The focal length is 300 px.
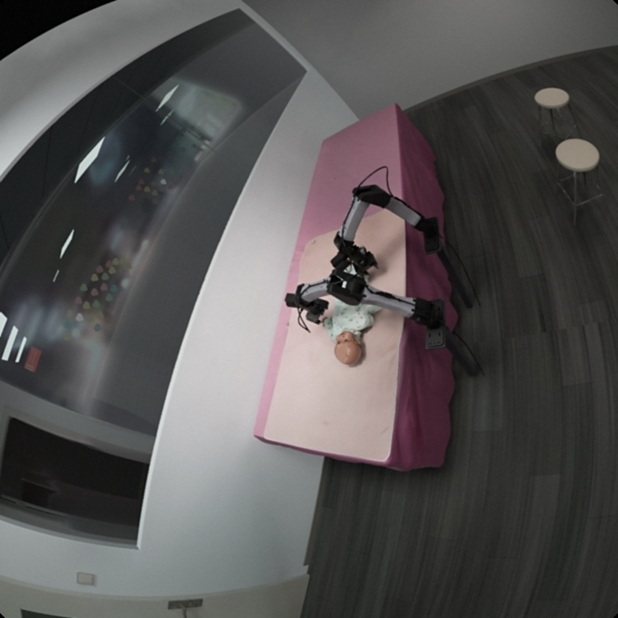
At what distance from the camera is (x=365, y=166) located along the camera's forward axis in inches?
76.18

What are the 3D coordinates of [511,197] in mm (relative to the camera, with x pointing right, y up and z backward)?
(1575, 871, -1841)

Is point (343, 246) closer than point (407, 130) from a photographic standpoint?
Yes

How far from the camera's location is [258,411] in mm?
1553

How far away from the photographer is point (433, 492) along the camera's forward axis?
140.1 centimetres

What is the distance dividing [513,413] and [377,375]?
914 mm

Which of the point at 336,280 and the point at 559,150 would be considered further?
the point at 559,150

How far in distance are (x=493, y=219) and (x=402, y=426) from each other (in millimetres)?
1751

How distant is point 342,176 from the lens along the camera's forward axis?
6.803ft

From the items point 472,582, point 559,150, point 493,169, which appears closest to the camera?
point 472,582

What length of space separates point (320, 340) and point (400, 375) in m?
0.484

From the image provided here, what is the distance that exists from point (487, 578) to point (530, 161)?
9.691ft

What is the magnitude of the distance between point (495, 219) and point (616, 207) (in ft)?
3.253

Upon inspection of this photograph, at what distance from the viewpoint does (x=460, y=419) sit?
151.3cm

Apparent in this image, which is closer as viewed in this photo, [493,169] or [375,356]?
[375,356]

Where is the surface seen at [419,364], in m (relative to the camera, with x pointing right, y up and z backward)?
(0.490, -0.245, -1.253)

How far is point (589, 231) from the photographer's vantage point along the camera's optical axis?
1310 millimetres

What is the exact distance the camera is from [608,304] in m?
1.105

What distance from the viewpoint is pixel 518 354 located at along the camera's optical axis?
56.31 inches

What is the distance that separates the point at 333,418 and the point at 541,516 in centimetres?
126.3

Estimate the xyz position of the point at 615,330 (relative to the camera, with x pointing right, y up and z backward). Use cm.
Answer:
(170.6, -11.9, -103.3)

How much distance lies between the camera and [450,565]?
109.0cm

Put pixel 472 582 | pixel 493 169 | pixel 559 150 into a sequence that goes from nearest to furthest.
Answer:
pixel 472 582, pixel 559 150, pixel 493 169
